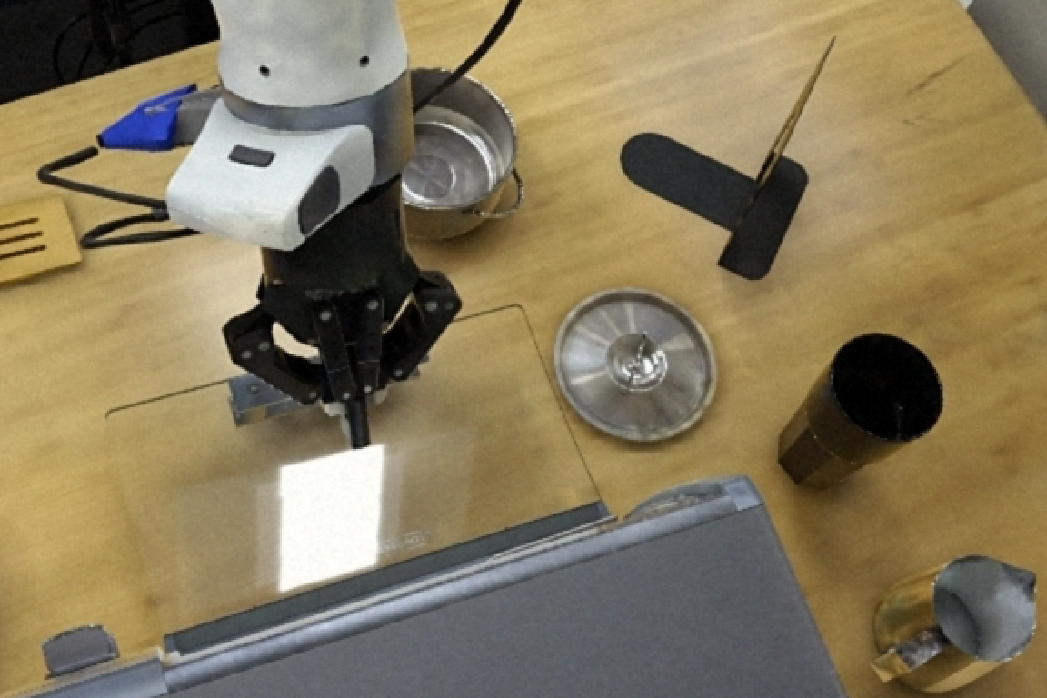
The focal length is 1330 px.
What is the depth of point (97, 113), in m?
0.99
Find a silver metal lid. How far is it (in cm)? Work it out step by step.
Location: (669, 377)
Opposite edges: (559, 326), (710, 401)
Size in the image = √((710 − 559)² + (401 − 326)²) = 169 px
True size ≈ 12.1 cm
Depth = focal length × true size ÷ size in the image = 1330 × 12.1 ÷ 169 = 95.2 cm
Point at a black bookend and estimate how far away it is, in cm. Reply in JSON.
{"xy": [702, 188], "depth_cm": 103.5}
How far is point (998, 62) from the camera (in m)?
1.13
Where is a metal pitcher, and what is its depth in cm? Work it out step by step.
Location: (922, 628)
Opposite edges: (872, 623), (1035, 623)
Size in the image = 1035 − 872 = 163 px
True size ≈ 10.5 cm
Depth = focal length × true size ÷ size in the image = 1330 × 10.5 ÷ 163 = 85.7 cm
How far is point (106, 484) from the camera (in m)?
0.88
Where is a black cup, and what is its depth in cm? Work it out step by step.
Location: (878, 393)
Opposite edges: (825, 368), (886, 459)
Size in the image = √((886 − 825)² + (459 − 368)²) = 110 px
True size ≈ 7.4 cm
Depth = focal length × true size ÷ size in the image = 1330 × 7.4 ÷ 110 = 89.5 cm
